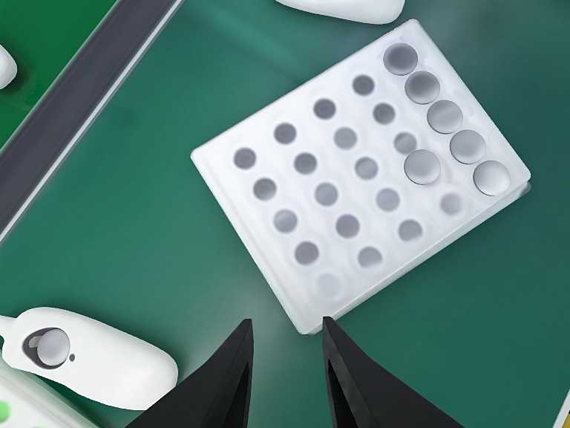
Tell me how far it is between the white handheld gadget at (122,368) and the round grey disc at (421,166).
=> 19.8 cm
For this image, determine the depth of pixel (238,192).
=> 15.8 cm
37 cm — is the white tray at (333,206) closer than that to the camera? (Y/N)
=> Y
